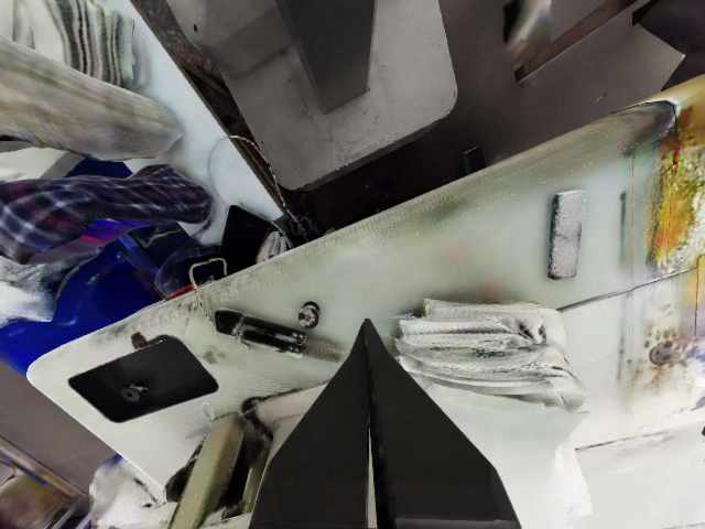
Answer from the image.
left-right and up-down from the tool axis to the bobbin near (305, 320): Left by 4.4 cm, down by 2.4 cm.
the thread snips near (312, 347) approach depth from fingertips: 3.1 cm.
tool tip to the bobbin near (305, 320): 5.9 cm.
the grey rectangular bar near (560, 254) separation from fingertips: 13.8 cm.
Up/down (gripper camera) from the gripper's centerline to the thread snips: Down.
